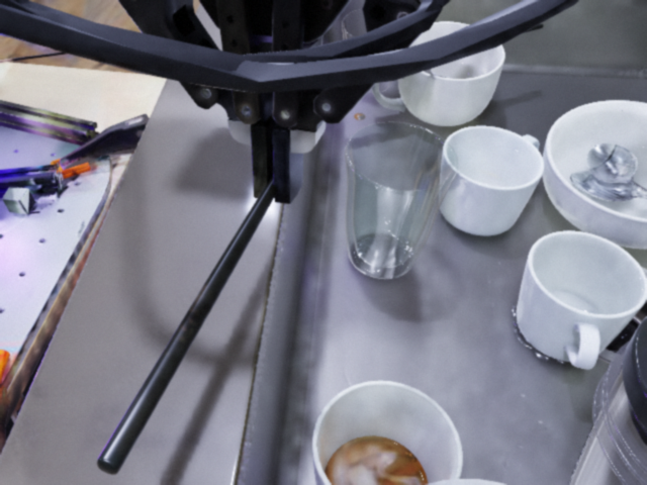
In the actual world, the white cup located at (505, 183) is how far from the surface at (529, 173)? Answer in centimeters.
3.5 cm
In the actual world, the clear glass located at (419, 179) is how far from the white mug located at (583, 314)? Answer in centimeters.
17.2 cm
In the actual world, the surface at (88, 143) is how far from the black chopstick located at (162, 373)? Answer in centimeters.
49.4 cm
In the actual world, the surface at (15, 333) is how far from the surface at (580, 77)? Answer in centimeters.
67.4 cm
